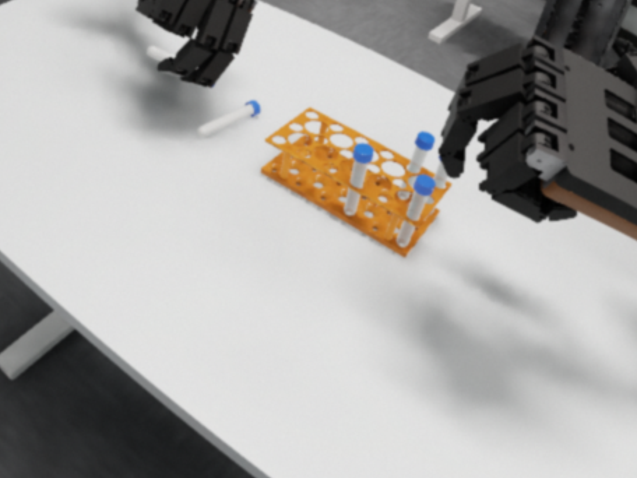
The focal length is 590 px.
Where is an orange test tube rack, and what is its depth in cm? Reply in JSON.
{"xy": [397, 207], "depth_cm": 62.5}
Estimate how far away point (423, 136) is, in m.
0.633
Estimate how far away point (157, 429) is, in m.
1.273
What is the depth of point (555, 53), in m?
0.380
